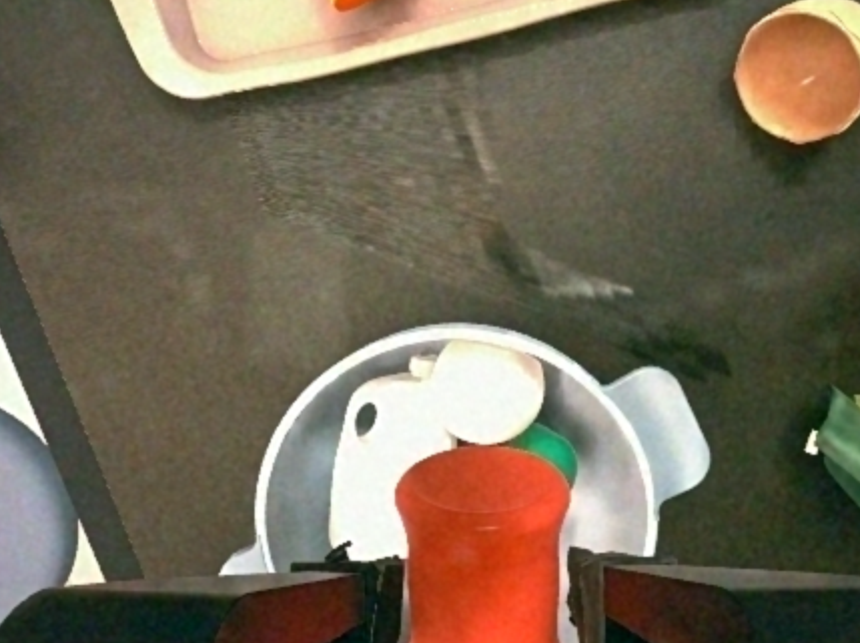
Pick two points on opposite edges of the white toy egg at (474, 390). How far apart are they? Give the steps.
True span ~ 3.6 cm
Edges: (431, 382), (541, 404)
Apparent span = sqrt((541 - 431)**2 + (404 - 382)**2) = 112 px
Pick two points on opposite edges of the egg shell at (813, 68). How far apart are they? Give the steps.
True span ~ 4.1 cm
Edges: (763, 18), (859, 113)
Apparent span = sqrt((859 - 763)**2 + (113 - 18)**2) = 135 px
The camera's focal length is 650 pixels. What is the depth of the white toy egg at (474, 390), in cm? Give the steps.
Distance from the camera = focal length * true span / apparent span = 650 * 3.6 / 112 = 20.9 cm
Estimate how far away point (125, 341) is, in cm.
24.5
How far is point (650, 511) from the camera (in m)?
0.193
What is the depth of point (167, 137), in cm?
23.4
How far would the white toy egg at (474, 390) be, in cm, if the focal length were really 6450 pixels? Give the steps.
Distance from the camera = focal length * true span / apparent span = 6450 * 3.6 / 112 = 207.3 cm
